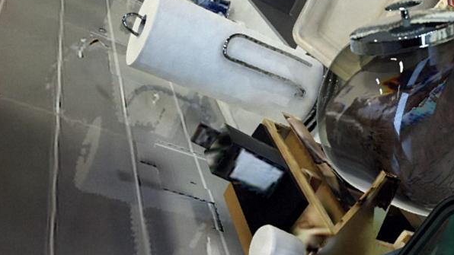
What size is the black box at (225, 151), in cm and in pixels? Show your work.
Actual span ≈ 10.8 cm
Edges: (192, 135), (282, 180)
Span in pixels = √((282 - 192)² + (180 - 135)²) = 101 px
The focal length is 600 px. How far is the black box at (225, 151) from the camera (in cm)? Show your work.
Distance from the camera = focal length × actual span / span in pixels = 600 × 10.8 / 101 = 64.2 cm
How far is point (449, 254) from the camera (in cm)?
45.1
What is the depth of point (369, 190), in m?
0.568
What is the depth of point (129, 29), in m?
0.932
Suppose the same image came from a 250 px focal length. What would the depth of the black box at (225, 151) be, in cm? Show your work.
Distance from the camera = focal length × actual span / span in pixels = 250 × 10.8 / 101 = 26.7 cm
